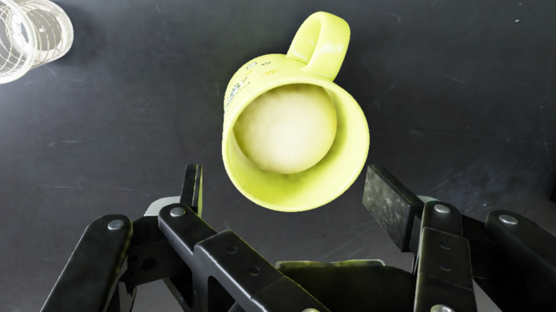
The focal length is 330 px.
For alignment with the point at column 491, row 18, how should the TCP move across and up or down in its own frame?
19.0 centimetres to the right, 7.4 centimetres up
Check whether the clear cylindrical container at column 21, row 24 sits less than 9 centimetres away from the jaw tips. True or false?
False
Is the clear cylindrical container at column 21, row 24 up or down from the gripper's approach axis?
Up
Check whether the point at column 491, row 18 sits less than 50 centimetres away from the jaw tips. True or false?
True
